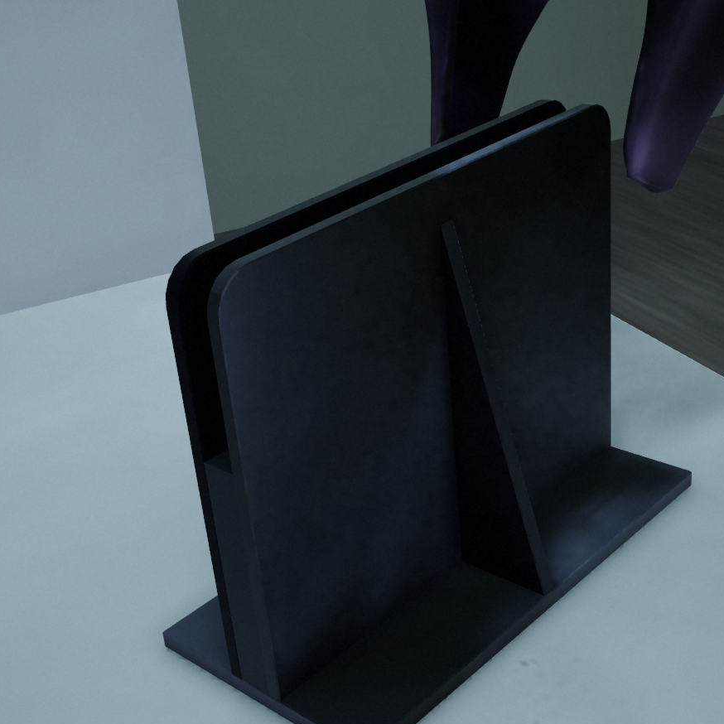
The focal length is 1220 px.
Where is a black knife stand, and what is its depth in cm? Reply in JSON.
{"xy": [451, 446], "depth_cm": 34.5}
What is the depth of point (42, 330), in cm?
58.0
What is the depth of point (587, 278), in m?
0.38
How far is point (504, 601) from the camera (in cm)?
34.4
